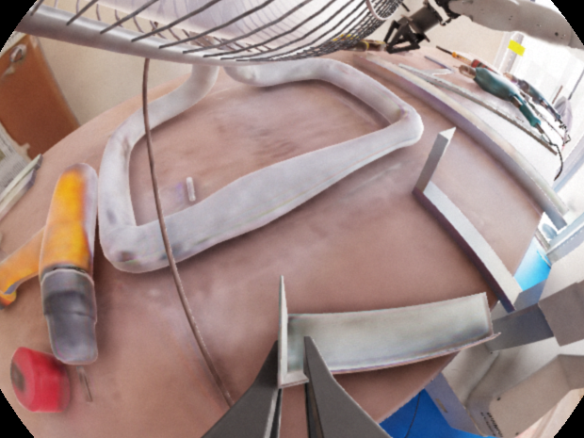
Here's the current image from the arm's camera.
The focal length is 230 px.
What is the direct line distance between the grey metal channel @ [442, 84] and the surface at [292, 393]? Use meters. 0.575 meters
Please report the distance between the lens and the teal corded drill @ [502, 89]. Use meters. 0.365 meters
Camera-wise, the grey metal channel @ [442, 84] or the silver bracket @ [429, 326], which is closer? the silver bracket
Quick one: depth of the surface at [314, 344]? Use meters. 0.085 meters
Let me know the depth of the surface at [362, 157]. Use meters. 0.199 meters
